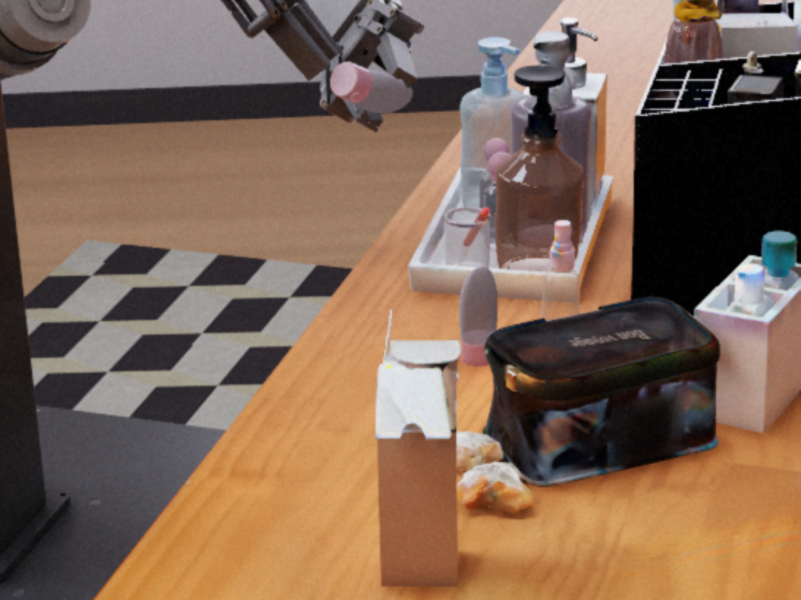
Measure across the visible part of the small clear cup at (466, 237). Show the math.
Real size: about 4.1 cm
Endpoints: (444, 237), (489, 237)
Apparent size = 489 - 444 = 45 px
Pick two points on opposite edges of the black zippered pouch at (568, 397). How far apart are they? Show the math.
Real size: about 18.5 cm
Endpoints: (488, 414), (717, 366)
Apparent size = sqrt((717 - 488)^2 + (414 - 366)^2) = 234 px
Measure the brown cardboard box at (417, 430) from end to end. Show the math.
Real size: about 17.7 cm
Endpoints: (414, 586), (419, 340)
Apparent size = sqrt((419 - 414)^2 + (586 - 340)^2) = 246 px
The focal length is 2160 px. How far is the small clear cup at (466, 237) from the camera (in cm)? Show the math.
Depth = focal length * real size / apparent size = 2160 * 4.1 / 45 = 196.8 cm
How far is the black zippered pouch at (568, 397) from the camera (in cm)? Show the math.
Depth = focal length * real size / apparent size = 2160 * 18.5 / 234 = 170.8 cm
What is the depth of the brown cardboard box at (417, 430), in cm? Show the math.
Depth = focal length * real size / apparent size = 2160 * 17.7 / 246 = 155.4 cm
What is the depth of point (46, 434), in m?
2.474
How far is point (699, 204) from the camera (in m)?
1.885
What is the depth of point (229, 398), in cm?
346.7
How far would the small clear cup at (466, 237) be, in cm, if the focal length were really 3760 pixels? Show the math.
Depth = focal length * real size / apparent size = 3760 * 4.1 / 45 = 342.6 cm
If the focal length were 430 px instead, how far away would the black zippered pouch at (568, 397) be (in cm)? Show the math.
Depth = focal length * real size / apparent size = 430 * 18.5 / 234 = 34.0 cm
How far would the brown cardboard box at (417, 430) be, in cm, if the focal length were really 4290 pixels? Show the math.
Depth = focal length * real size / apparent size = 4290 * 17.7 / 246 = 308.7 cm
